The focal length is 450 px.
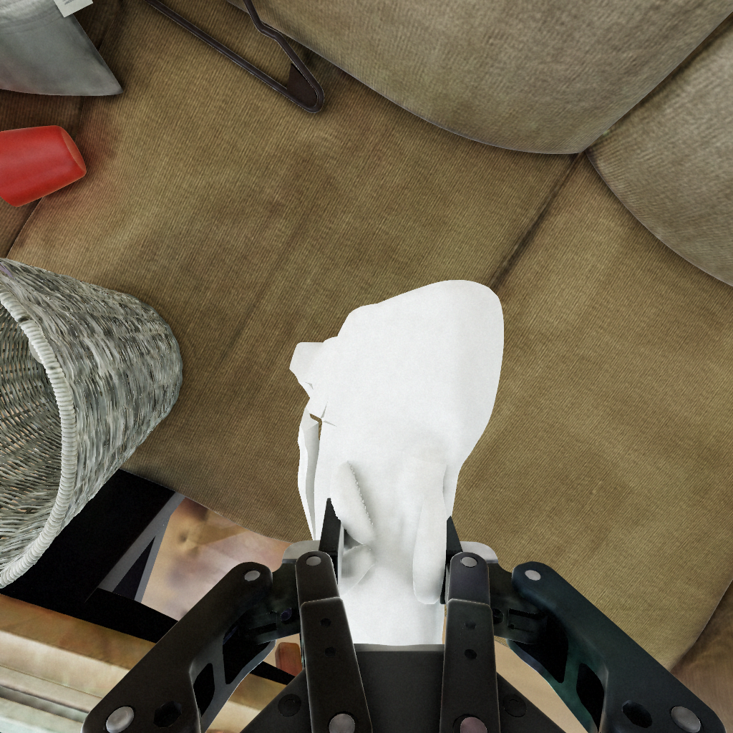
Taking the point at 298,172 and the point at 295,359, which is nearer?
the point at 295,359

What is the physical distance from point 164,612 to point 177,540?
9.37 inches

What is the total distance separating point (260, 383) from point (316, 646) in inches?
19.34

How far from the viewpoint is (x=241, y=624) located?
13.8 cm

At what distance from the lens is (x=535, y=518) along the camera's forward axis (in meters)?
0.626

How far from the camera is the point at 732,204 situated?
15.68 inches

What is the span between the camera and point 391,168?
534 mm

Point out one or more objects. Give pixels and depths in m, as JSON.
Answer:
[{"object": "grey wicker basket", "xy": [125, 382], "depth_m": 0.408}, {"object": "white cloth", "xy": [389, 497], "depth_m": 0.174}, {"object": "clothes hanger", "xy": [308, 88], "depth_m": 0.488}]

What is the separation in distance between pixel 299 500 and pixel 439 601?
509 mm

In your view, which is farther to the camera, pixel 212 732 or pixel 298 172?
pixel 298 172

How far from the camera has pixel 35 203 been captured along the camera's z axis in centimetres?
56.3

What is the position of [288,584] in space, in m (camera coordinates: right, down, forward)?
(-0.025, 0.069, 0.143)

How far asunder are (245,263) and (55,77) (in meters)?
0.263

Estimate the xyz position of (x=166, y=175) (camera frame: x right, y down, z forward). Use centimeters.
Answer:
(-23.3, -22.2, 52.7)

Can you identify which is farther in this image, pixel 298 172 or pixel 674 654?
pixel 674 654

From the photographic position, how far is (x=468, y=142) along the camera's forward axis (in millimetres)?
536

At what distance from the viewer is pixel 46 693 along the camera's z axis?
0.380m

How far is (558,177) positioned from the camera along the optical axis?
55.4 cm
